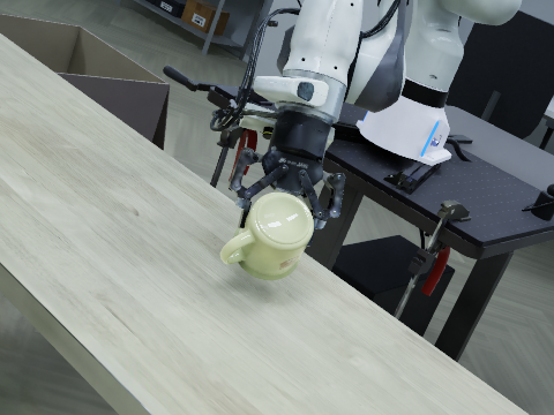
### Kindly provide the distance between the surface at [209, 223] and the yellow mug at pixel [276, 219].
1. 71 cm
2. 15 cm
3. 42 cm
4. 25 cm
4. 25 cm

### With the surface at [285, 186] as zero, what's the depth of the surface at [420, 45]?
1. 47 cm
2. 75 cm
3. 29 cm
1. 47 cm

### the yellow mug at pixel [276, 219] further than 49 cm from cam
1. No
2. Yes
2. Yes

